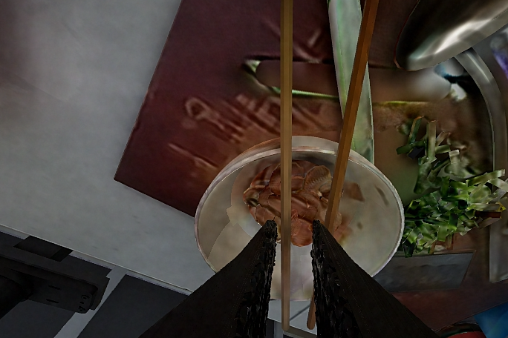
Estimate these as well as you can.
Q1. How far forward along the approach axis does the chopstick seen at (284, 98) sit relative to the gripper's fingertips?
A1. 1.9 cm

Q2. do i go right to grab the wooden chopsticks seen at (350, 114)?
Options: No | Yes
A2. Yes

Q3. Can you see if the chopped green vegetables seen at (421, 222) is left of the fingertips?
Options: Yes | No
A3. No

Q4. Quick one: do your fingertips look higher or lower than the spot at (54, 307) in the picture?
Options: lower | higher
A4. higher

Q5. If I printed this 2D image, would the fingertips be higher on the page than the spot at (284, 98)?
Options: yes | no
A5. no

